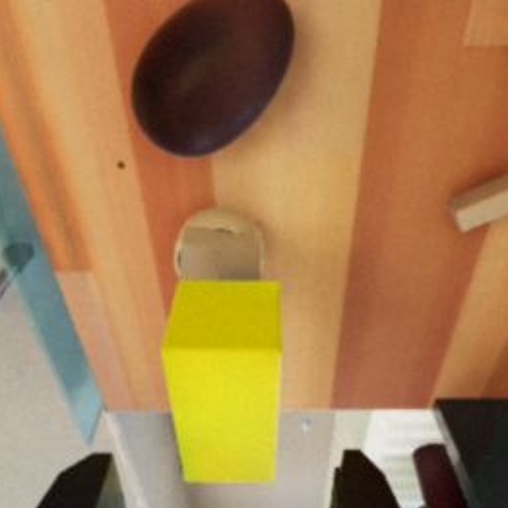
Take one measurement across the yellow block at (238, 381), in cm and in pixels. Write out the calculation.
True size ≈ 2.8 cm
Opposite edges: (166, 381), (281, 381)
Size in pixels = 281 - 166 = 115 px
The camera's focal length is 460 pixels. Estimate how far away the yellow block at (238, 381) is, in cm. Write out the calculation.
Distance = focal length × true size / size in pixels = 460 × 2.8 / 115 = 11.2 cm
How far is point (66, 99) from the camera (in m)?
0.167
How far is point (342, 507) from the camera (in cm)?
9.8
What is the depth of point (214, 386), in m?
0.114
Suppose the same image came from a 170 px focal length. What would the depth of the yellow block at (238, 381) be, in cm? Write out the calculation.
Distance = focal length × true size / size in pixels = 170 × 2.8 / 115 = 4.1 cm
